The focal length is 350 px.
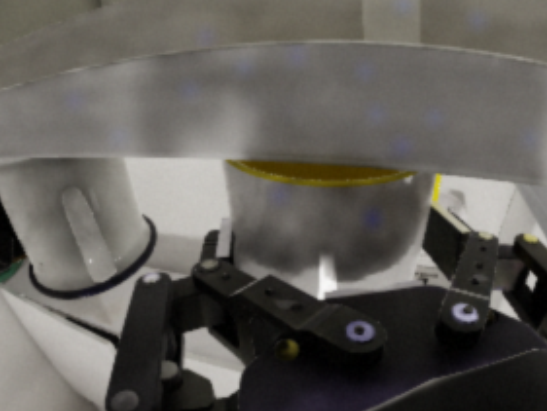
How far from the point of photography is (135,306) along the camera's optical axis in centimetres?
9.0

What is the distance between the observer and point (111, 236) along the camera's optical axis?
0.578 ft

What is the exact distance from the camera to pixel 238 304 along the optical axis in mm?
91

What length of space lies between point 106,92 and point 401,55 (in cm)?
8.9

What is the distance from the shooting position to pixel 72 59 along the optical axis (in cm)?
12.5

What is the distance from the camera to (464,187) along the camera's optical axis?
0.66 meters

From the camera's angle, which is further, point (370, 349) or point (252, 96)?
point (252, 96)

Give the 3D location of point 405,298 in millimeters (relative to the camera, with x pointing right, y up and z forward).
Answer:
(36, -25, 88)

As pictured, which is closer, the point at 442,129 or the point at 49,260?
the point at 442,129

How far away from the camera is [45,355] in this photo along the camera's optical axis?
118.7 cm

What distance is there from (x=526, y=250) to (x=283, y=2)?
115mm

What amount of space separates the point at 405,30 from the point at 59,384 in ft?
5.77

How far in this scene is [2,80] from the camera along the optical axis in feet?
0.46

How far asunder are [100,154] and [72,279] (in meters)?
0.09

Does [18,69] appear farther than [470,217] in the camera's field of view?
No

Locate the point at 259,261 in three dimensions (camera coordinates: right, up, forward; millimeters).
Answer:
(-5, -20, 121)

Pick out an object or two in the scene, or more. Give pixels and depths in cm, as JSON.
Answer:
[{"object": "white mug", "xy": [57, 226], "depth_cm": 15.4}]

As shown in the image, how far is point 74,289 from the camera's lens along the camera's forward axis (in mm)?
171
